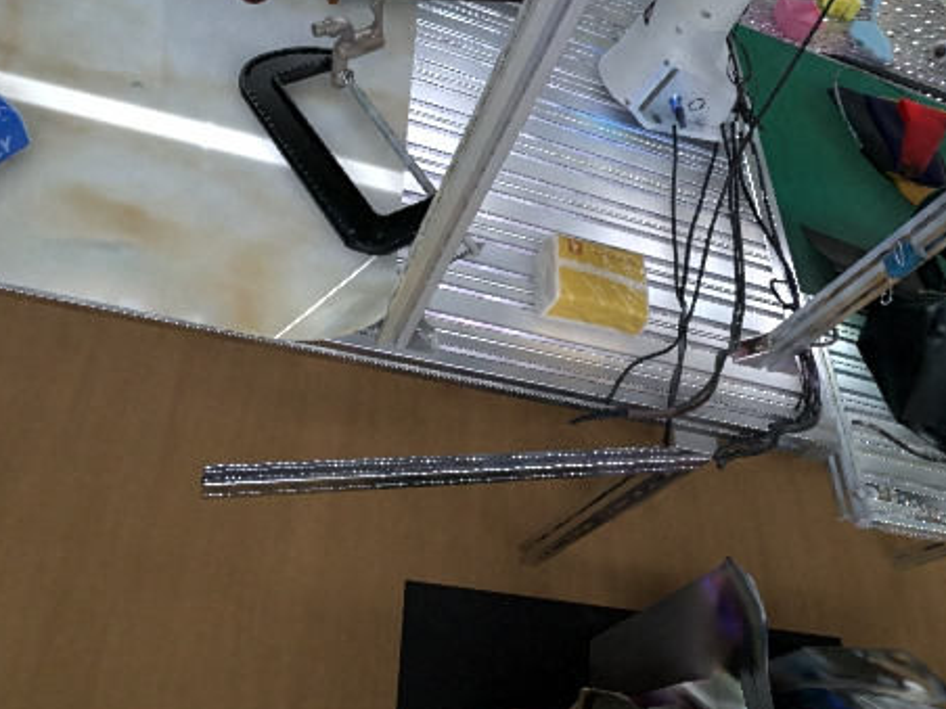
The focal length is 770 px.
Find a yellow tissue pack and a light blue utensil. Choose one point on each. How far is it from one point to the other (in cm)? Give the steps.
Yellow tissue pack: pixel (622, 291), depth ≈ 84.7 cm
Light blue utensil: pixel (867, 32), depth ≈ 159.0 cm
Gap across the image ≈ 89.6 cm
Depth gap = 159.0 − 84.7 = 74.3 cm
Distance = √(gap across the image² + depth gap²) = √(89.6² + 74.3²) = 116.4 cm
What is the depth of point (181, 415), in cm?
143.1
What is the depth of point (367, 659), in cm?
132.9
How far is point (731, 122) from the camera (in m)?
1.13
